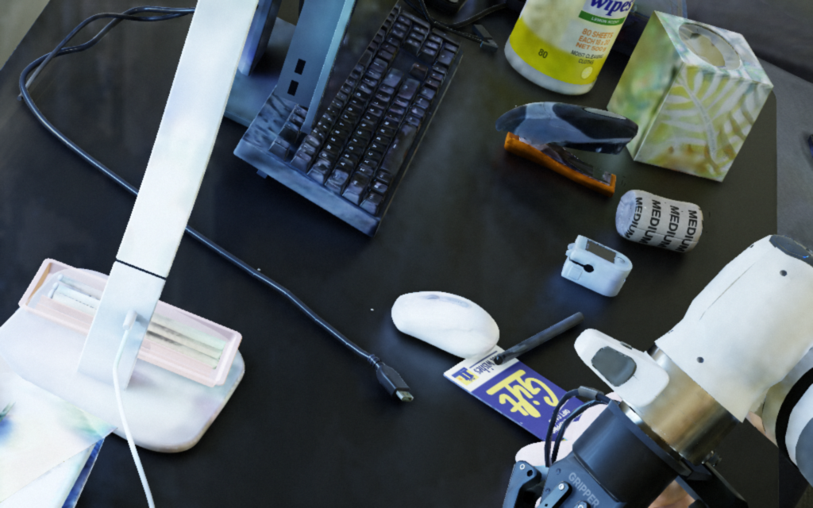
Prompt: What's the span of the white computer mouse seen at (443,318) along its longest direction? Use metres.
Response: About 0.10 m, I think.

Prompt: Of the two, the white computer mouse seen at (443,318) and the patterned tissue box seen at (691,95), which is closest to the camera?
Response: The white computer mouse is nearer the lens.

